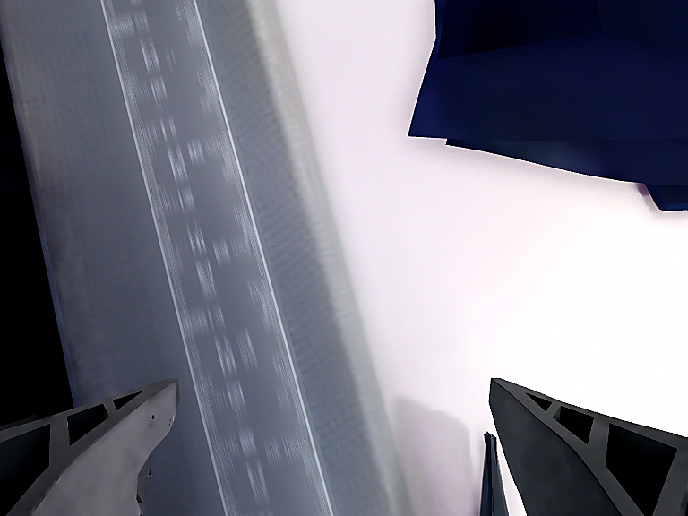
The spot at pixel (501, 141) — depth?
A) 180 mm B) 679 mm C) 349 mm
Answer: A) 180 mm
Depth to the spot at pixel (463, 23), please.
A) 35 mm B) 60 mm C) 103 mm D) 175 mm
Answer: D) 175 mm
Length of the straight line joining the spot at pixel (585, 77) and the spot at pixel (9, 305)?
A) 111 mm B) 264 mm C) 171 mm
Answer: B) 264 mm
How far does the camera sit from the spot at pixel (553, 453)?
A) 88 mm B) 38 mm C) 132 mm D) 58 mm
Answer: A) 88 mm
